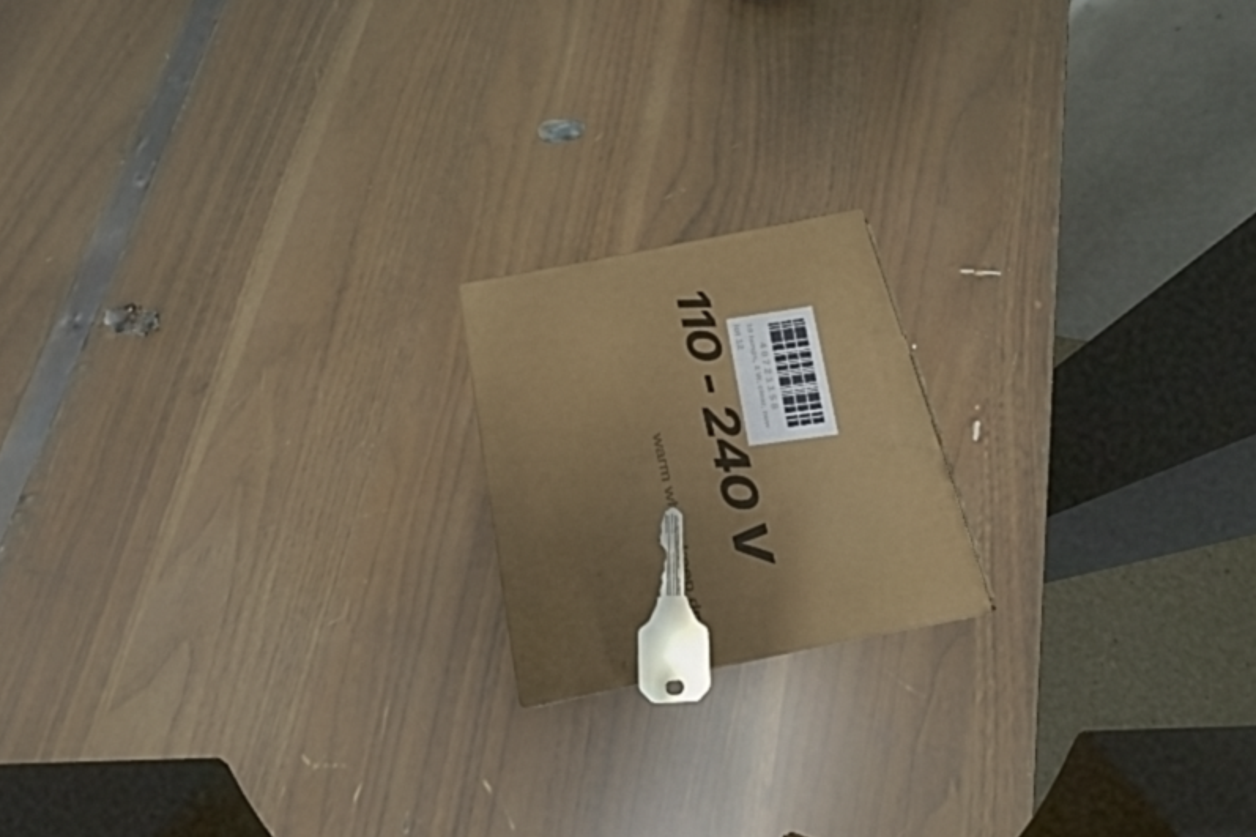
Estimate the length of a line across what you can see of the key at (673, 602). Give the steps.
Physical size ≈ 6.1 cm
Endpoints: (673, 507), (673, 702)
Size in pixels = 702 - 507 = 195 px
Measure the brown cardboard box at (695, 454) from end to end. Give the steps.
Physical size ≈ 15.2 cm
Endpoints: (488, 497), (932, 405)
Size in pixels = sqrt((932 - 488)^2 + (497 - 405)^2) = 453 px
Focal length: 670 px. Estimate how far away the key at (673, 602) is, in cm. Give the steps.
Depth = focal length * physical size / size in pixels = 670 * 6.1 / 195 = 21.0 cm
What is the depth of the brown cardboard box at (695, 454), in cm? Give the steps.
Depth = focal length * physical size / size in pixels = 670 * 15.2 / 453 = 22.5 cm
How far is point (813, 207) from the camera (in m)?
0.350
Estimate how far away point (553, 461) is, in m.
0.224
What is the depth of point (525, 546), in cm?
21.7
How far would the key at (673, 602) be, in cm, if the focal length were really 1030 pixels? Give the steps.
Depth = focal length * physical size / size in pixels = 1030 * 6.1 / 195 = 32.2 cm
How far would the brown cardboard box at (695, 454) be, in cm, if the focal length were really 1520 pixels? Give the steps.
Depth = focal length * physical size / size in pixels = 1520 * 15.2 / 453 = 51.0 cm
